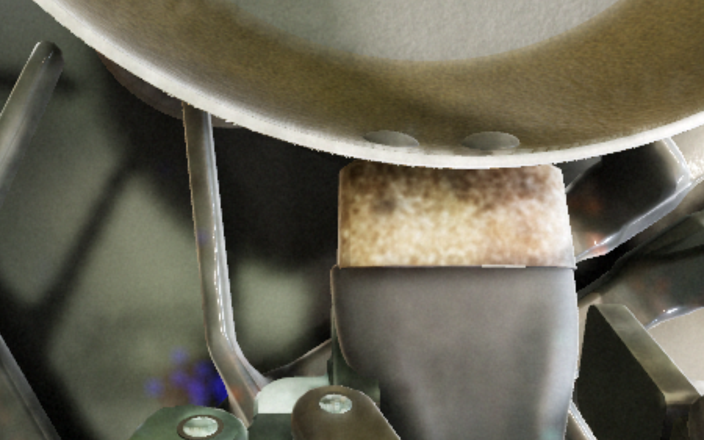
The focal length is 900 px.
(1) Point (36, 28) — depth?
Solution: 0.24 m, roughly.
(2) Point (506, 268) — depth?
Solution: 0.14 m, roughly.
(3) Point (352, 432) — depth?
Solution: 0.12 m, roughly.
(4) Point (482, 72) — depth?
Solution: 0.18 m, roughly.
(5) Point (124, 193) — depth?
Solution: 0.23 m, roughly.
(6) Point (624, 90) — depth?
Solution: 0.17 m, roughly.
